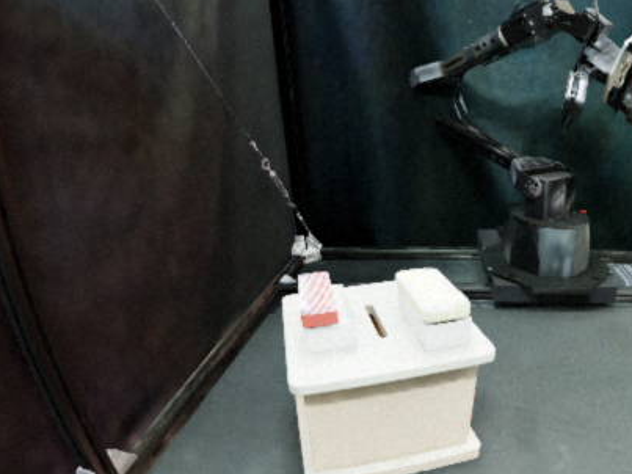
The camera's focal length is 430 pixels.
How far off is point (236, 266) from whoever took this picture? 58.1 cm
What is the depth value of point (601, 220)? 70.9 cm
In this image, which is closer: the rice block @ (452, 331) or point (308, 13)? the rice block @ (452, 331)
Point (391, 430) is less than 10 cm from camera, true? (yes/no) no
